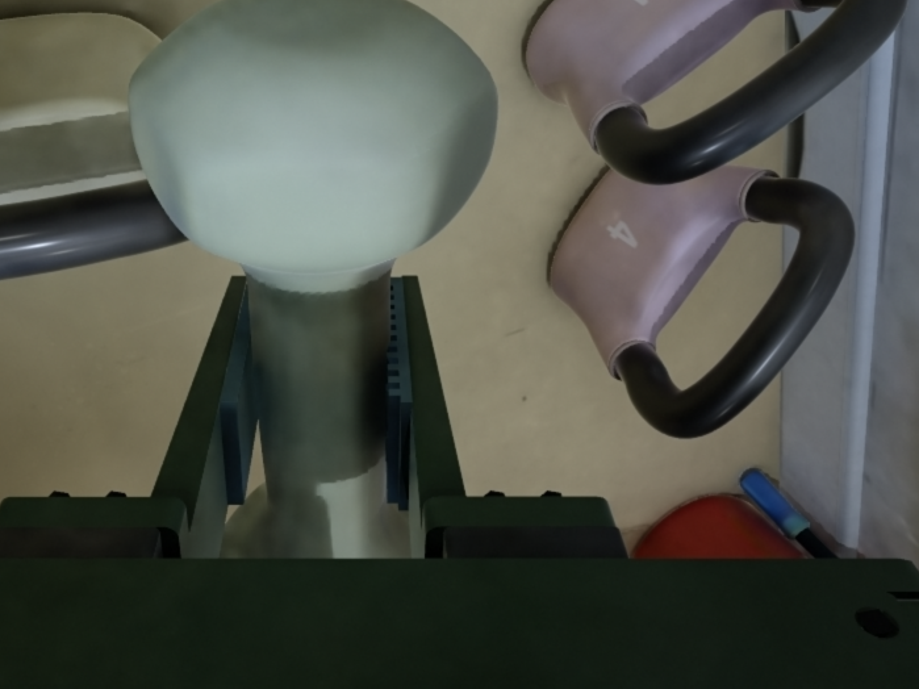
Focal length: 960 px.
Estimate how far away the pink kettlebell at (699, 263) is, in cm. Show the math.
True size ≈ 14.7 cm
Edges: (614, 377), (770, 169)
Size in the image = sqrt((770 - 614)^2 + (377 - 169)^2) = 260 px
Distance from the camera = focal length * true size / size in the image = 960 * 14.7 / 260 = 54.3 cm
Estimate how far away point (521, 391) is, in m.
0.675
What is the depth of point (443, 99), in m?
0.137
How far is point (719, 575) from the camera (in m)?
0.117
